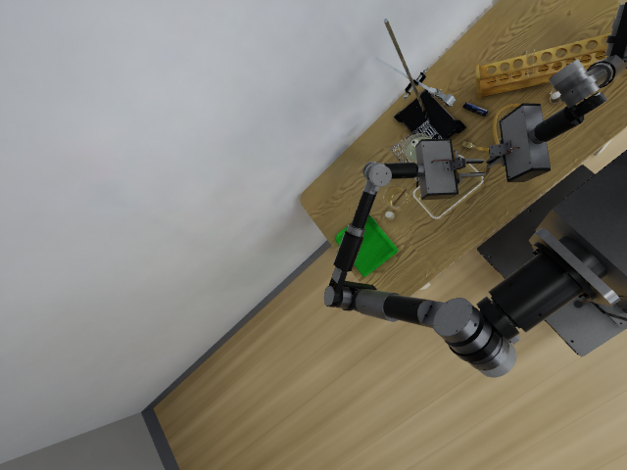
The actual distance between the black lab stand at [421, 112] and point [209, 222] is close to eighty-seven centimetres.
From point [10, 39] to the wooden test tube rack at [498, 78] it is one hundred twenty-six centimetres.
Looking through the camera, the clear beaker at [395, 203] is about one hundred thirty-two centimetres away.
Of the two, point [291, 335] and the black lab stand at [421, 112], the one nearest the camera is the black lab stand at [421, 112].
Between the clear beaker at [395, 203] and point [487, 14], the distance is seventy-three centimetres.
